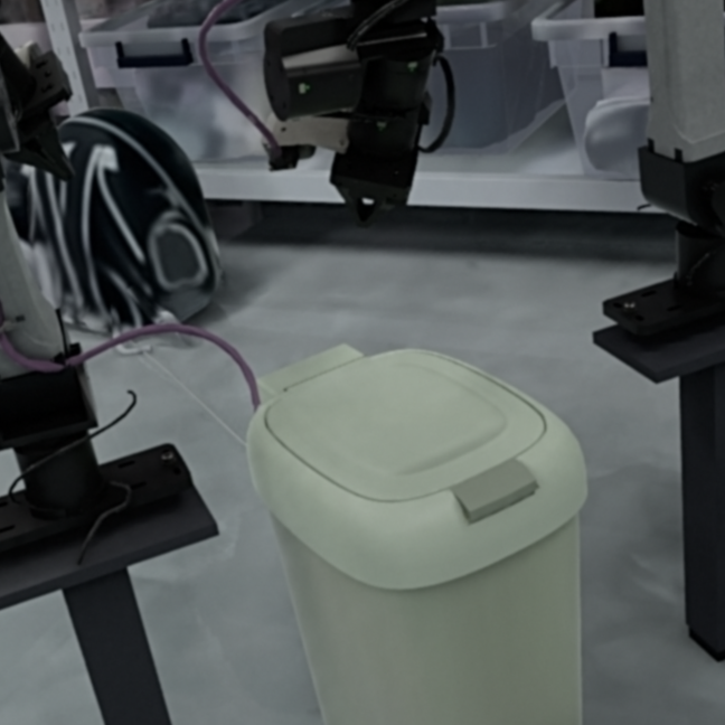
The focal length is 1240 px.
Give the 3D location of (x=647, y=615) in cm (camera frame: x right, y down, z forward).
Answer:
(31.8, 28.5, 141.4)

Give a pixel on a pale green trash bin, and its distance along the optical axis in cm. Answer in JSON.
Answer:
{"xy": [412, 511], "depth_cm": 94.2}

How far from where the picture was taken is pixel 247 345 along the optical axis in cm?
220.1

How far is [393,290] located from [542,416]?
129.9 cm

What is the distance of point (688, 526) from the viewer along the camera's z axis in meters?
1.30

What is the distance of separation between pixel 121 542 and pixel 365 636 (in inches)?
8.44

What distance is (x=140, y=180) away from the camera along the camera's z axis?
218.6 centimetres

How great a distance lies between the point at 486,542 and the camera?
3.137ft

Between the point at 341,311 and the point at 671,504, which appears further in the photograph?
the point at 341,311

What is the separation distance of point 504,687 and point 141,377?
123.8cm

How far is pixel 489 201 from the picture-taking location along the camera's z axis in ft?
7.47

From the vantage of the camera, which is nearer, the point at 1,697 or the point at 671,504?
the point at 1,697

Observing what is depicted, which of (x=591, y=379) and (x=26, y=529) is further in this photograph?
(x=591, y=379)

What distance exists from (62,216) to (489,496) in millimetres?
1494

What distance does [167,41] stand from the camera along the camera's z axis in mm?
2399

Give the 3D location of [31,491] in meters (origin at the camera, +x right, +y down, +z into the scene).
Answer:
(-0.263, 0.103, 0.974)

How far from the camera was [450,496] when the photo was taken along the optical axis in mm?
951

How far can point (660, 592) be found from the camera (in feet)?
4.75
